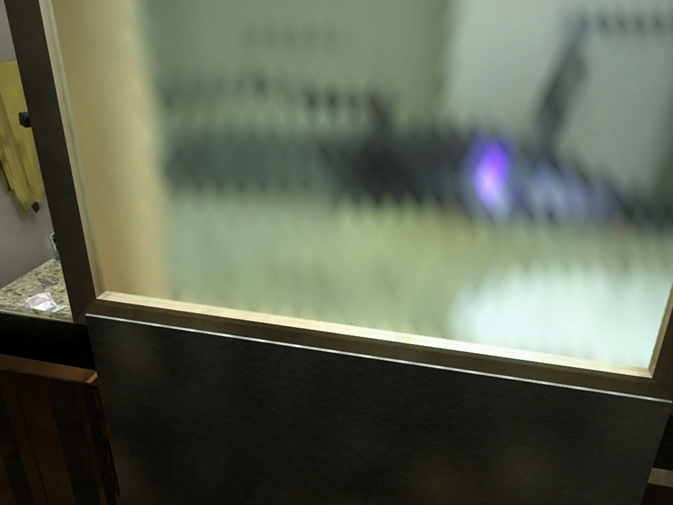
Input: Please determine whether the surface at (319, 310) is closer to the camera than the surface at (361, 59).
Output: No.
Input: Now determine: the surface at (124, 426) or the surface at (235, 2), which is farther from the camera? Reply in plain English.
Output: I'd go with the surface at (124, 426).
Input: Could you estimate how far the surface at (84, 365) is from the camera? Roughly is fine. Reply in plain English.
Output: It's about 0.89 m away.
Input: Tell me how far into the scene the surface at (112, 400) sits, measured from the camera. Roughly is fine. Reply in plain English.
Output: 0.89 m from the camera.
Input: From this vantage point, how far off is the surface at (77, 348)? Roughly is fine. Reply in plain English.
Output: 0.87 m from the camera.
Input: Estimate the true distance between the surface at (77, 348) and the surface at (112, 400). Roughly is fine. Reply in plain English.
Output: Looks like 0.10 m.
Input: What's the length of the vector from the surface at (124, 426) to the surface at (361, 59)? Roughly is fine. Reply in plain English.
Output: 0.68 m
